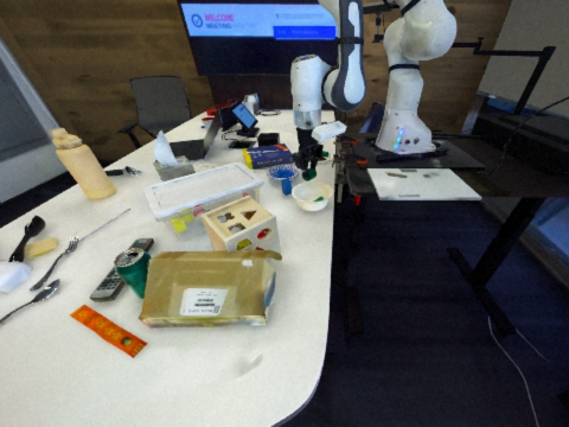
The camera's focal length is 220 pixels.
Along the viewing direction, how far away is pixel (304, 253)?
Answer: 66.0 cm
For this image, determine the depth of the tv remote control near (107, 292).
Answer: 60.8 cm
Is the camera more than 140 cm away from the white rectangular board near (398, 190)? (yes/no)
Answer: no
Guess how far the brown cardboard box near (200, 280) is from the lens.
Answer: 51.3 cm
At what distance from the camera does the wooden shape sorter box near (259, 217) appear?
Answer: 60.8 cm
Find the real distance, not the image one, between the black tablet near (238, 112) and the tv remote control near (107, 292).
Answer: 125.1 cm
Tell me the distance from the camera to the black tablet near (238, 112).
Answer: 151.3 cm
